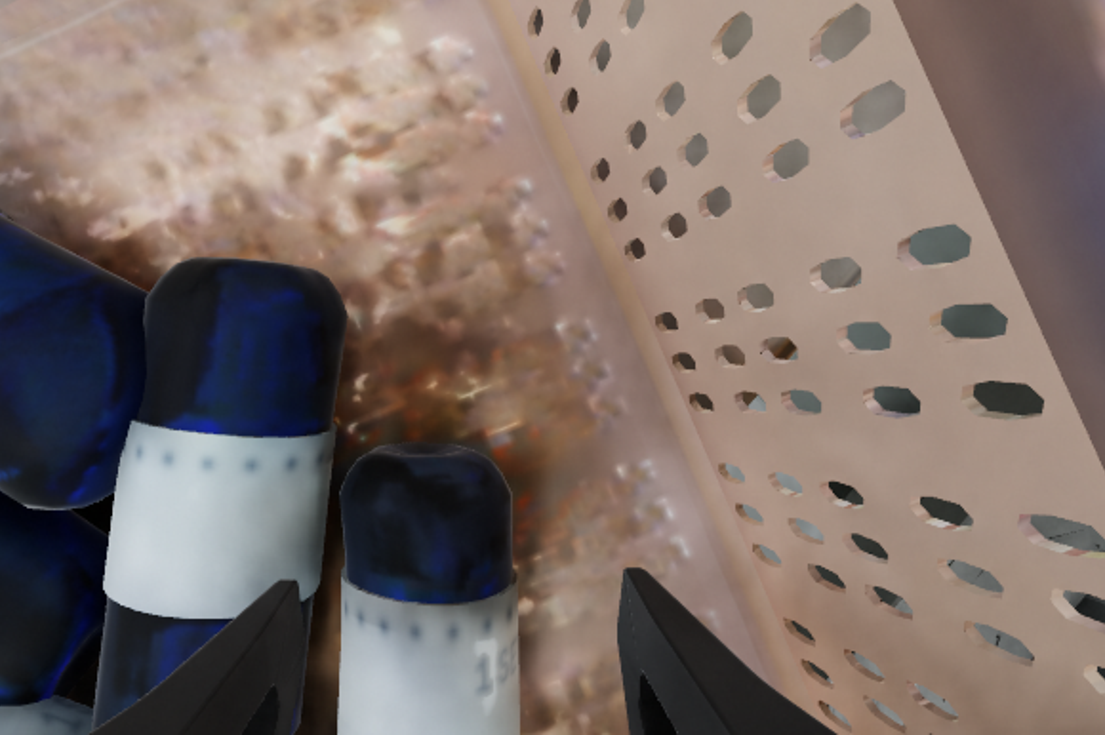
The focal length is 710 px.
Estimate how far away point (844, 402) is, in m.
0.102
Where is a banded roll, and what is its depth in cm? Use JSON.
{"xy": [397, 593], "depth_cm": 12.8}
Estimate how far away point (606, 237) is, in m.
0.155
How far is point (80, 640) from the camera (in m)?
0.138
